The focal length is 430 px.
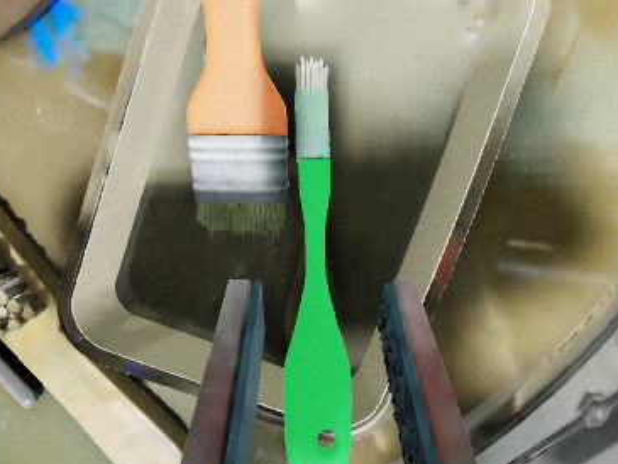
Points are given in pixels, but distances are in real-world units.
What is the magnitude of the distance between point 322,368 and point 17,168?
146 mm

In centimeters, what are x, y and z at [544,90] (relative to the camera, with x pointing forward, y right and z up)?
(17.0, 9.5, 5.7)

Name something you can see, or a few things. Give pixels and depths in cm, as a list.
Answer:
- orange paint brush (227, 143): 14.8 cm

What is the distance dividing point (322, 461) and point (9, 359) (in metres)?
0.14

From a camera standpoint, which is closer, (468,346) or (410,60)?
(410,60)

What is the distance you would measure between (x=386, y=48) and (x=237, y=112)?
0.06m

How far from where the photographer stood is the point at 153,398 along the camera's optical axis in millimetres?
189

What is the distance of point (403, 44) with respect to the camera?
6.02 inches

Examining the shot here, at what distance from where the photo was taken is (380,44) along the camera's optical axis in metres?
0.15

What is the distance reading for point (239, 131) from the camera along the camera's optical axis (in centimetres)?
14.7

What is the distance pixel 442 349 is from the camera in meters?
0.19

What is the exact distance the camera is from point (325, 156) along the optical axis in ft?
0.49

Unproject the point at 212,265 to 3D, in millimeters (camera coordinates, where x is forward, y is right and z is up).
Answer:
(164, -37, -12)

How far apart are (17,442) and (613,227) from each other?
0.896ft

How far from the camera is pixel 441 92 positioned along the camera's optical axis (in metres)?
0.15

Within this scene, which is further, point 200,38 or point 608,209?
point 608,209

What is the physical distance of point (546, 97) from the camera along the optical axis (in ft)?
0.56
